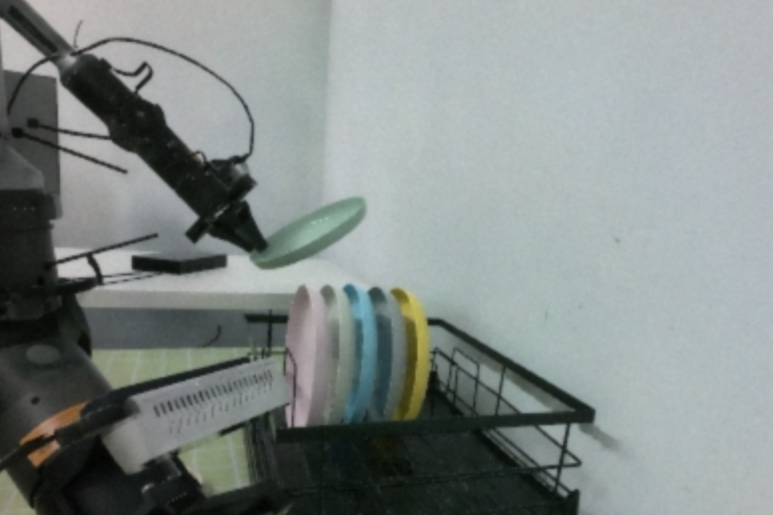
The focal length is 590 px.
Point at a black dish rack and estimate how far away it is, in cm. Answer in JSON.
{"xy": [516, 420], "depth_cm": 52.0}
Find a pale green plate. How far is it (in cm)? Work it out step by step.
Pixel: (294, 246)
Edge pixels: (254, 265), (365, 203)
Size in pixels = √((365 - 254)² + (265 - 203)²) = 127 px
True size ≈ 18.5 cm
Depth = focal length × true size / size in pixels = 590 × 18.5 / 127 = 85.9 cm
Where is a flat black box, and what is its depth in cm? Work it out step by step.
Pixel: (172, 260)
Edge pixels: (132, 262), (227, 262)
Size in pixels = 227 - 132 = 95 px
True size ≈ 21.8 cm
Depth = focal length × true size / size in pixels = 590 × 21.8 / 95 = 135.4 cm
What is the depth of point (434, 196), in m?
1.016
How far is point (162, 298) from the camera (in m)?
1.101
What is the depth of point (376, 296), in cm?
75.6
